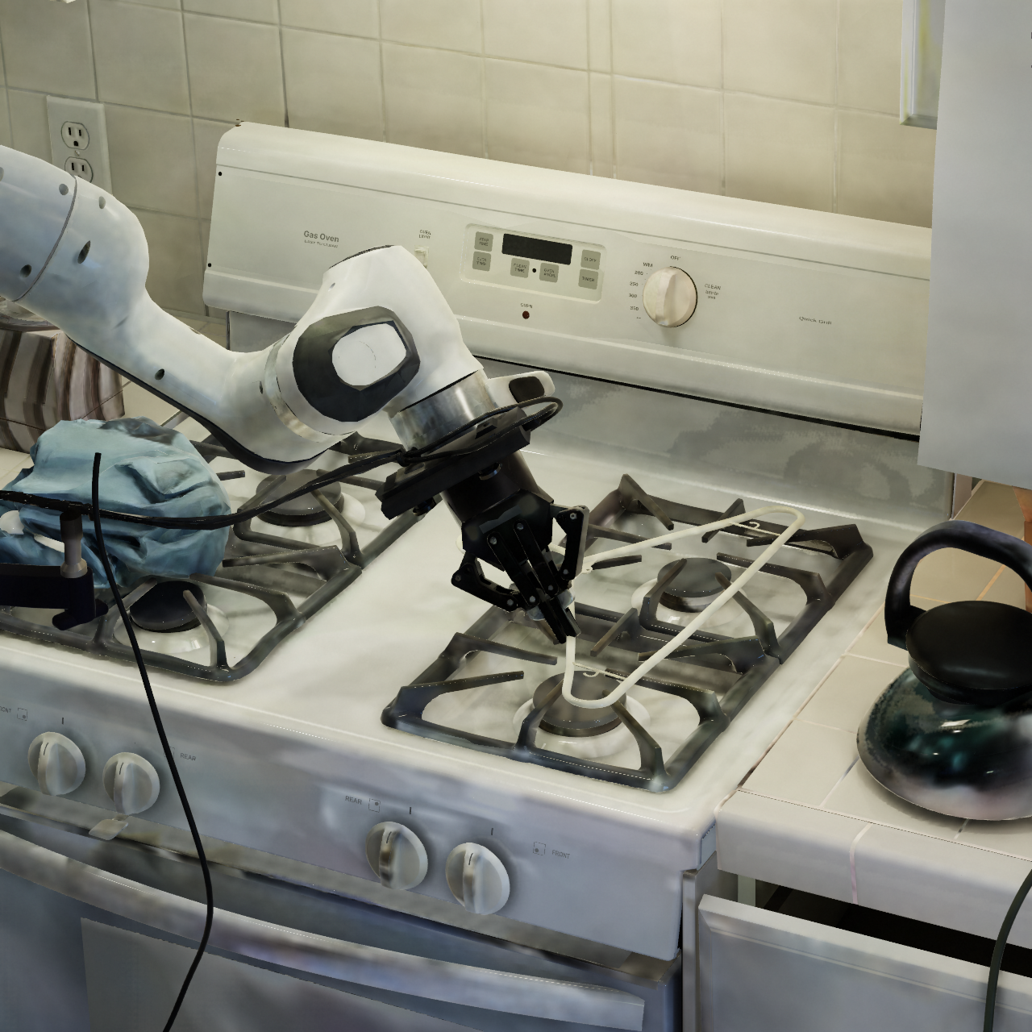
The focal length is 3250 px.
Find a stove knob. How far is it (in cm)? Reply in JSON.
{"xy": [400, 867], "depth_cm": 259.3}
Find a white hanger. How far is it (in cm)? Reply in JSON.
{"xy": [570, 655], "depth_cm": 262.3}
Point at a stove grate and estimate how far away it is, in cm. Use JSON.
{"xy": [326, 563], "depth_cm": 287.1}
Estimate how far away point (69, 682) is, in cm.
272.2
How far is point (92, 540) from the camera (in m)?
2.84
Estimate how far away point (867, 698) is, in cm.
265.0
